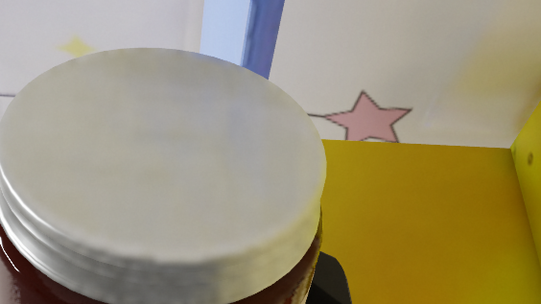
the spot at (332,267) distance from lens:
23.9 centimetres
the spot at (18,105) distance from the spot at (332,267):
12.0 centimetres
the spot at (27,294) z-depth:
13.4 centimetres
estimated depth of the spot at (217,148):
14.4 centimetres
